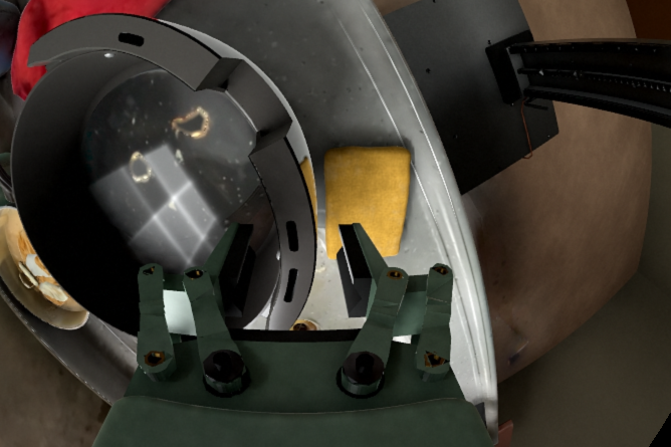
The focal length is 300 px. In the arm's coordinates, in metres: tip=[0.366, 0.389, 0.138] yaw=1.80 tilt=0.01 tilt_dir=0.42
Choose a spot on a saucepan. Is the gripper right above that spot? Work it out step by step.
Saucepan: at (7, 246)
Going straight down, the gripper lands at: (296, 180)
Gap right in the picture ≈ -0.381 m
Gap up in the picture ≈ -0.070 m
Picture right, in the arm's axes = (cos(yaw), sin(yaw)) = (cos(1.80), sin(1.80)) = (-0.227, 0.974)
Picture up, in the arm's axes = (-sin(yaw), cos(yaw)) = (-0.974, -0.227)
Move = gap right · picture right + gap up · picture up = -0.381 · (-0.227, 0.974) + (-0.070) · (-0.974, -0.227) = (0.155, -0.355) m
Goal = tip + move = (0.366, 0.389) + (0.155, -0.355) = (0.521, 0.034) m
Length of the move = √(0.155² + (-0.355)²) = 0.387 m
Lined up (within 0.02 m)? 0.387 ≥ 0.02, so no
